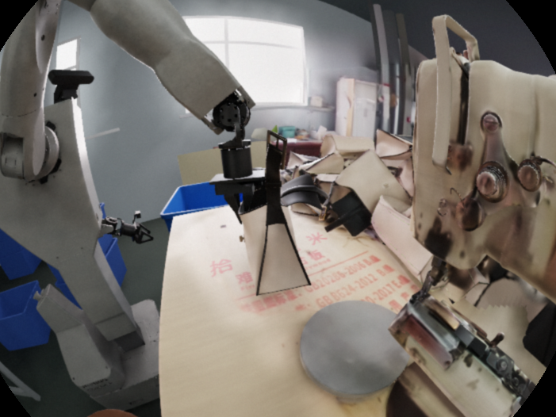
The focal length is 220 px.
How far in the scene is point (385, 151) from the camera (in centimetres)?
65.3

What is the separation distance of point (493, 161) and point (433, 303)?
0.571 feet

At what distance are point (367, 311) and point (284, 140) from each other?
0.318 metres

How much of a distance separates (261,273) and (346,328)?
0.567 feet

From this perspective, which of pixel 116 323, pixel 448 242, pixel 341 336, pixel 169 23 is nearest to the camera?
pixel 448 242

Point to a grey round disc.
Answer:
(354,335)

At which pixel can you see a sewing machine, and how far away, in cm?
(471,106), 9.3 cm

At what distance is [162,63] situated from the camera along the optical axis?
23.4cm

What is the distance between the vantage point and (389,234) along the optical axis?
0.515 m

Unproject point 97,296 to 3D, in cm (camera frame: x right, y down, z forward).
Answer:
(-63.9, 30.9, 53.7)

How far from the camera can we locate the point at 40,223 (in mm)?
369

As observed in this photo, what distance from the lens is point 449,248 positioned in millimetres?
143

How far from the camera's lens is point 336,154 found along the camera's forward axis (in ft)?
2.760

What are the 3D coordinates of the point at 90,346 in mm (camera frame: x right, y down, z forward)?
(-729, 534, 495)

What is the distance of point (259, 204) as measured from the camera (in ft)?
1.922

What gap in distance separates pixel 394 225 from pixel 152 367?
40.51 inches

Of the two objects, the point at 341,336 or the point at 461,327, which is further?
the point at 341,336

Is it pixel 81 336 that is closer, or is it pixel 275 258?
pixel 275 258

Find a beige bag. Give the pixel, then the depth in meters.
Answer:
(316, 166), 0.876 meters

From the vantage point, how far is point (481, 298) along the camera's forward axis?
0.304 m
